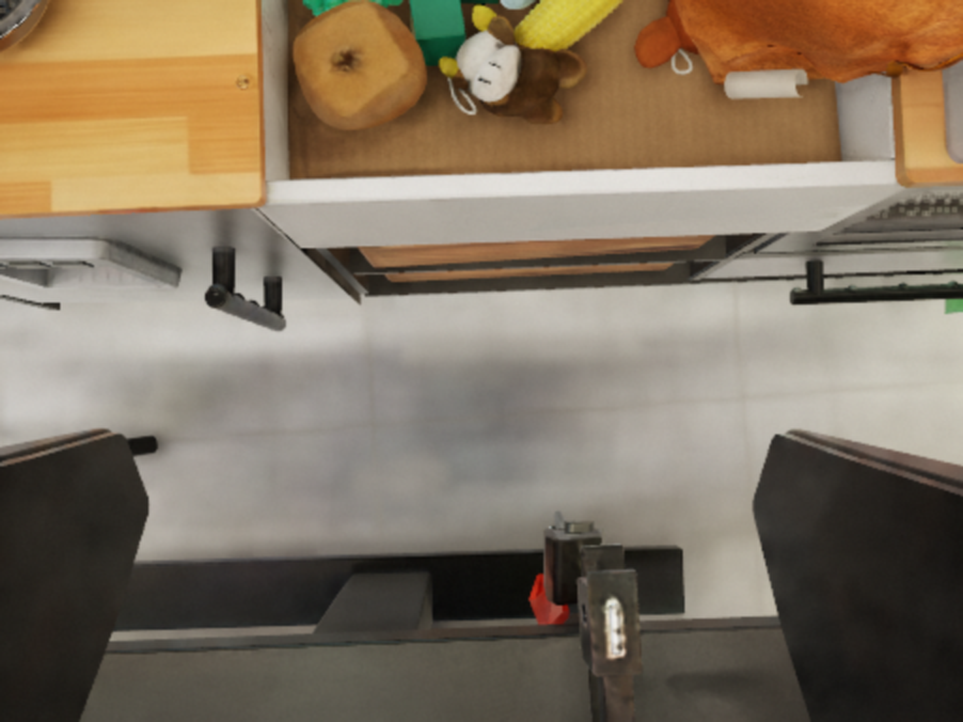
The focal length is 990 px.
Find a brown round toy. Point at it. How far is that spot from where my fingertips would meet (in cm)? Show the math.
Where the fingertips would meet: at (449, 465), depth ≈ 9.8 cm
Brown round toy: at (373, 64), depth ≈ 53.7 cm
Ahead = object depth - fingertip depth = 53.7 - 9.8 = 43.9 cm
Right of the fingertips ≈ -5.6 cm
Down from the fingertips ≈ -17.2 cm
Total distance = √(ahead² + right² + down²) = √(43.9² + (-5.6)² + (-17.2)²) = 47.5 cm
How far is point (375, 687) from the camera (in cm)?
35.3
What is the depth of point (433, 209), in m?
0.54
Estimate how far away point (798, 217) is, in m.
0.60
